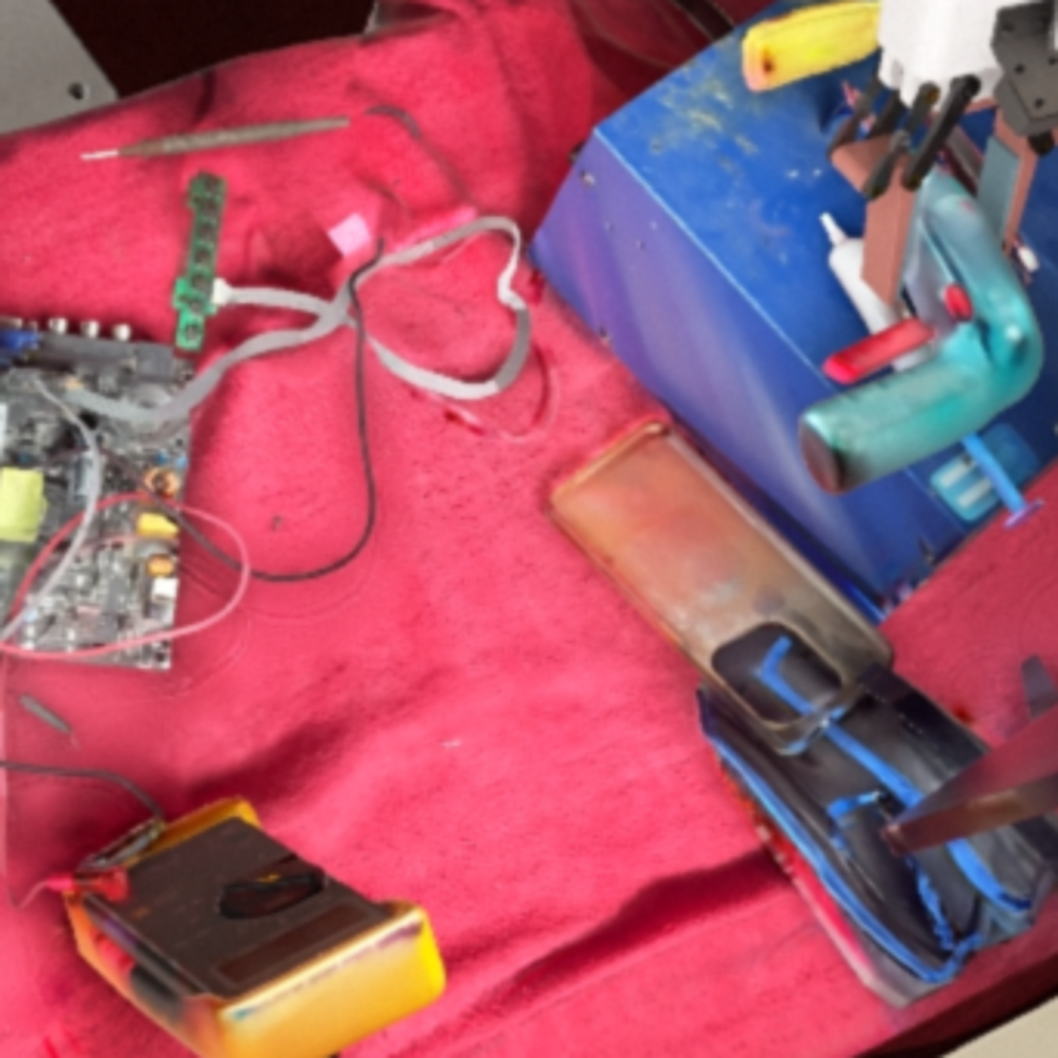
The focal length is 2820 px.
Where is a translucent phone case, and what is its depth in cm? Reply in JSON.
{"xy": [685, 552], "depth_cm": 130.3}
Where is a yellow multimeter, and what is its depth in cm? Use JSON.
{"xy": [233, 951], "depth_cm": 103.7}
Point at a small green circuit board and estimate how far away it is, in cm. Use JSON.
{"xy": [208, 295], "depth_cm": 129.4}
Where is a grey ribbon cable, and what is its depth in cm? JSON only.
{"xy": [196, 391], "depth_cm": 126.6}
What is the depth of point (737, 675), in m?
1.287
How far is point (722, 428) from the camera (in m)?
1.301
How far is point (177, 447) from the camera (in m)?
1.255
